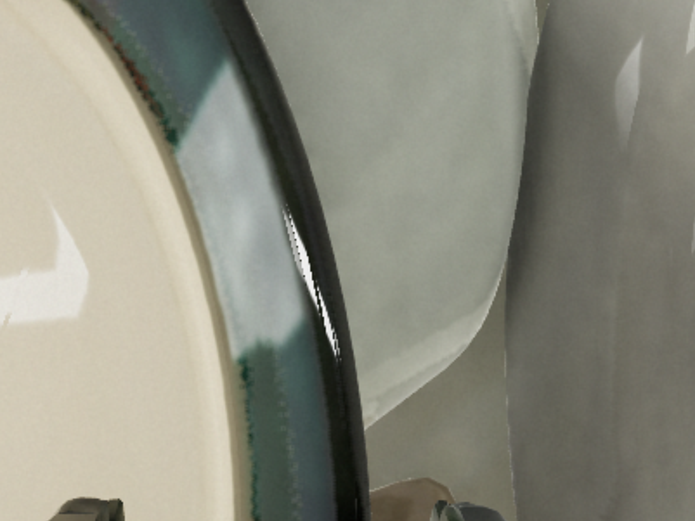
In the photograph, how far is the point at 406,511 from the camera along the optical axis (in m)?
0.281

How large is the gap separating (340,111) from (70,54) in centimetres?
4.0

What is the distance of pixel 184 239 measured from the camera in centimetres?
17.5

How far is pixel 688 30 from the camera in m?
0.220

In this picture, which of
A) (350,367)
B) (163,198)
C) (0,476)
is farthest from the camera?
(0,476)

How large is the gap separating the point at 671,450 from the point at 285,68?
87 mm

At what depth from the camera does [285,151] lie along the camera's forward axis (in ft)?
0.479

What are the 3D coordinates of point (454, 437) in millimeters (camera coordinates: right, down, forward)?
(22, 36, 283)

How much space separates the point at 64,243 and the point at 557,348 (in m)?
0.086

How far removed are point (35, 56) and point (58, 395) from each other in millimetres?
52

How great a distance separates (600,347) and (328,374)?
0.100m

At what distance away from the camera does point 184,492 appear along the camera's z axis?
192 millimetres

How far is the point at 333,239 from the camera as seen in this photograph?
211 mm

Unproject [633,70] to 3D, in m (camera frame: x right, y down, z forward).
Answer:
(0.046, -0.031, 0.228)

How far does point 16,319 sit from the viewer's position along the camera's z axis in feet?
0.728

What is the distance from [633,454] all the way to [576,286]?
0.099ft

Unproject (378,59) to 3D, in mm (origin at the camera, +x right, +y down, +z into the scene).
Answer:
(5, -30, 211)

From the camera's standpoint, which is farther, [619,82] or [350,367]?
[619,82]

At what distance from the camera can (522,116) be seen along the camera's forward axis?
24.4 centimetres

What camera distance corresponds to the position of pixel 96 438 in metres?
0.209

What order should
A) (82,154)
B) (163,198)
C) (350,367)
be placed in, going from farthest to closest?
(82,154)
(163,198)
(350,367)

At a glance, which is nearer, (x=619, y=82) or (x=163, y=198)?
(x=163, y=198)

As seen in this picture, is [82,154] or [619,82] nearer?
[82,154]
